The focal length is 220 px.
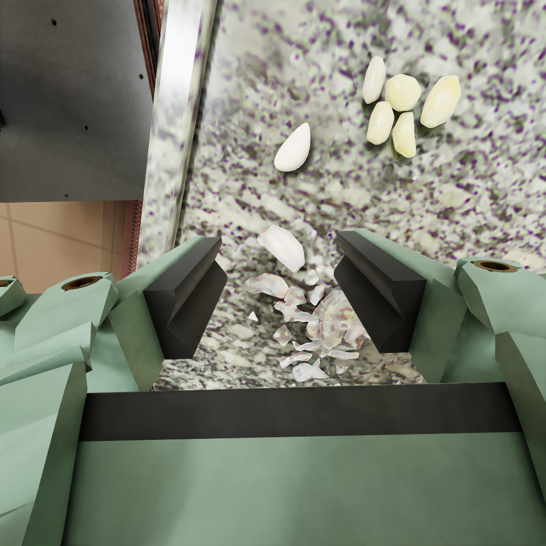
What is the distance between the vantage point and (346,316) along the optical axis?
15.3 centimetres

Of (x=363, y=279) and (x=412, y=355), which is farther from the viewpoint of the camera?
(x=363, y=279)

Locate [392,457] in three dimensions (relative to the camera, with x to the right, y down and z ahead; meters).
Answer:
(0.010, 0.015, 0.018)

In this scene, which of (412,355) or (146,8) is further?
(146,8)

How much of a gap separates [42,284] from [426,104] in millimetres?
1619

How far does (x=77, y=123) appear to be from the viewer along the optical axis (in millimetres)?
533

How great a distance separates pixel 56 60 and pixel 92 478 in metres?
0.82

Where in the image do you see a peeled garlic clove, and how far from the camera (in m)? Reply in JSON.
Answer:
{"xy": [379, 112], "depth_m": 0.108}

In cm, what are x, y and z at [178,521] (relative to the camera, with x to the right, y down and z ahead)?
(-0.7, 1.7, 1.5)

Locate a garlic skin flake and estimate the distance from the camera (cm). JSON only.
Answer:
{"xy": [335, 324], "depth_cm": 15.5}

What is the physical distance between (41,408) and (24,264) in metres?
1.60

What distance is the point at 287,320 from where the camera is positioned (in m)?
0.17

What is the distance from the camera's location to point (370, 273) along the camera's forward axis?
0.206 ft

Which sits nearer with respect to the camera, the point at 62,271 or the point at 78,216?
the point at 78,216

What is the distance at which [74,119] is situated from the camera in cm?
52.9

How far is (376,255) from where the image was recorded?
6.5cm

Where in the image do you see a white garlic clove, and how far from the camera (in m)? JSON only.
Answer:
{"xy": [290, 161], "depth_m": 0.117}

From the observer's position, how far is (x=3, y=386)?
0.02 m

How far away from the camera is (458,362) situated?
43 millimetres

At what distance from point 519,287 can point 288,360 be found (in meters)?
0.17
